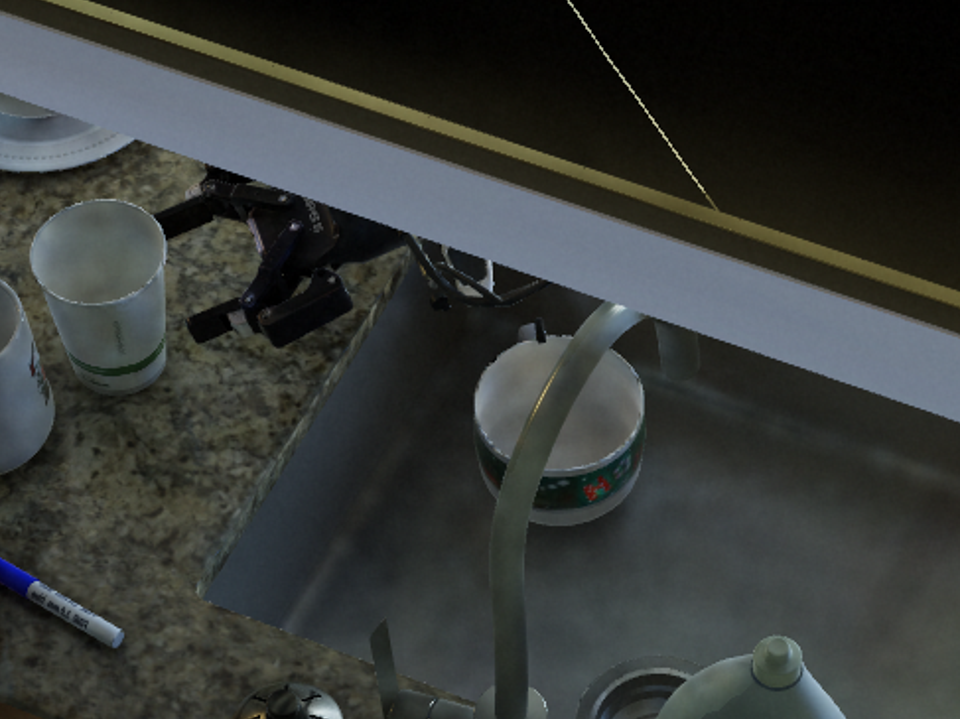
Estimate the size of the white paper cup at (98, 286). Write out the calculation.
True span ~ 12.8 cm
Edges: (98, 199), (98, 393)
Span in the image = 393 - 199 = 194 px
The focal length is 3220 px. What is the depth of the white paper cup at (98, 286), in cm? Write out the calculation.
Depth = focal length * true span / span in the image = 3220 * 12.8 / 194 = 212.5 cm
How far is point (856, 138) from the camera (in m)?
1.272
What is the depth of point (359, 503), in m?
2.273
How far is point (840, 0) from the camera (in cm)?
121.5
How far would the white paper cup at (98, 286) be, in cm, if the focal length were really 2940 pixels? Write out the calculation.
Depth = focal length * true span / span in the image = 2940 * 12.8 / 194 = 194.0 cm
